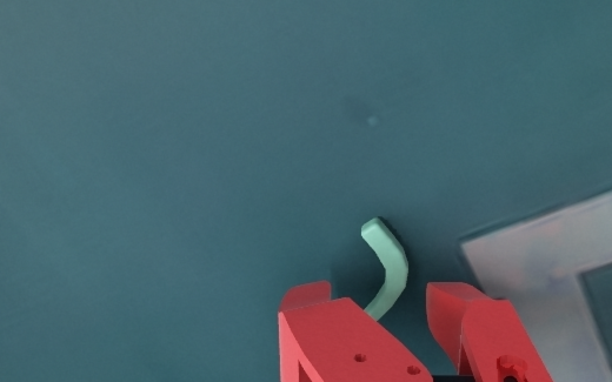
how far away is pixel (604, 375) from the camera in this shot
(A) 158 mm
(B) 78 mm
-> A
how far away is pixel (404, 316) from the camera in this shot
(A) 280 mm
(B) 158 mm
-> B
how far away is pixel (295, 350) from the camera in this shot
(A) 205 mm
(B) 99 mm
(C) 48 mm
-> B
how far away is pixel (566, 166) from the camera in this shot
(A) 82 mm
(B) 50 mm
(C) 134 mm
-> C
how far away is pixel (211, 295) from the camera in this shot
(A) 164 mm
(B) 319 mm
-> A
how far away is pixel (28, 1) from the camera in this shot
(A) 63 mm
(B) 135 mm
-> B
